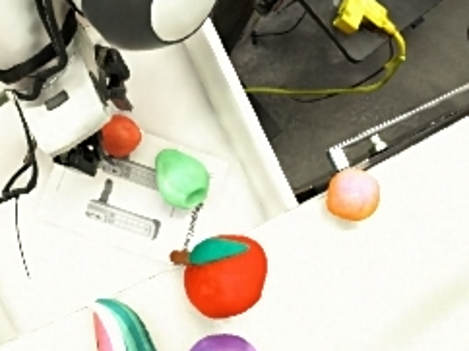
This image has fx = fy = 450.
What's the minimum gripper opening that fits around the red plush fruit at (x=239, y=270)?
7.3 cm
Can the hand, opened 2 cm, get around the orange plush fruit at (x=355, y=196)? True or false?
false
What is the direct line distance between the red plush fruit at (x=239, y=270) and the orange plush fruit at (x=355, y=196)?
14.4 cm
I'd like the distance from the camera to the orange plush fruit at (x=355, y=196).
42.6 cm
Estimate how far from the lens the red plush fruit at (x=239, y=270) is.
34.0 cm
